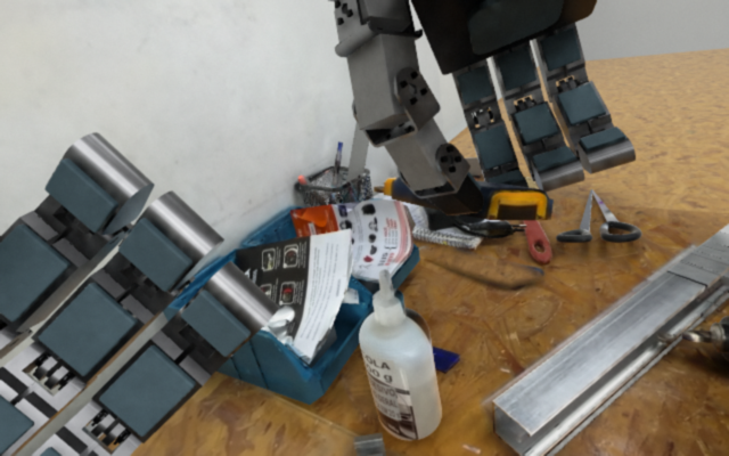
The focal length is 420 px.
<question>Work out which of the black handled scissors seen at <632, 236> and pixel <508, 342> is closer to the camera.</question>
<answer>Should be pixel <508, 342>.</answer>
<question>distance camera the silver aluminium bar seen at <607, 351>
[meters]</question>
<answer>About 0.311 m from the camera.</answer>
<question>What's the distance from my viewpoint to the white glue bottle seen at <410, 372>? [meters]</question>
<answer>Maybe 0.278 m.</answer>
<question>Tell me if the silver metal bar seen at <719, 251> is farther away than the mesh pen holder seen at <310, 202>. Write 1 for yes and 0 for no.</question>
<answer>0</answer>
